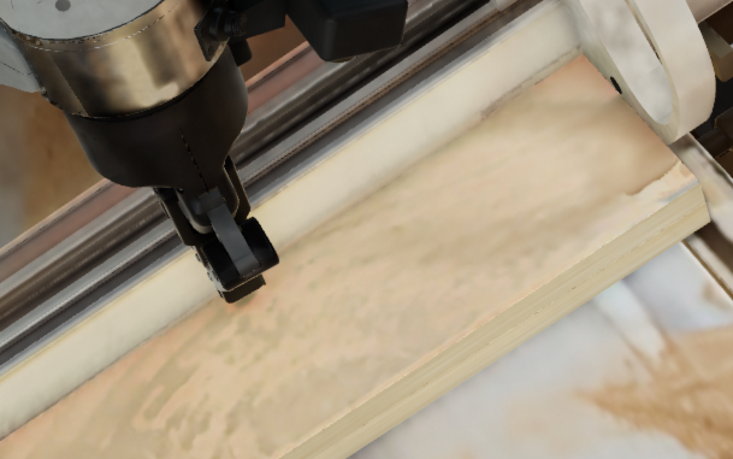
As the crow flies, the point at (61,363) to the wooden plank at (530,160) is 10 inches.
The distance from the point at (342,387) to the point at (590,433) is 5 inches.
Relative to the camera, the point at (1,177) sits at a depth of 38 inches.
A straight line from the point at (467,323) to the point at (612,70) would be 5 inches long.
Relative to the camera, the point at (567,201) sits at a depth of 31 inches.
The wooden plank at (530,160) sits 32 inches from the camera.
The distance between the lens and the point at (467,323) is 30 inches.
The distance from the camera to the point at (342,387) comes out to 31 inches.
